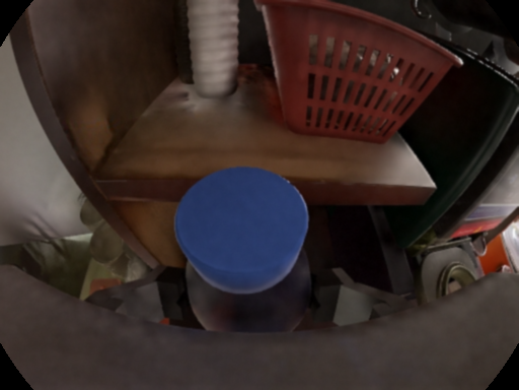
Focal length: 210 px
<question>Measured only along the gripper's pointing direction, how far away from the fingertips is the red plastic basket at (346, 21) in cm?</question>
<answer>0.8</answer>
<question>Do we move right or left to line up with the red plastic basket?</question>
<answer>right</answer>
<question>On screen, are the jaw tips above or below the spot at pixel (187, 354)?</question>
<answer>above</answer>
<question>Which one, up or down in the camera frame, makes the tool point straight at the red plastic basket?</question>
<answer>up</answer>
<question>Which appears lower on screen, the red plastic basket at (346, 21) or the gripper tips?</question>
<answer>the gripper tips</answer>
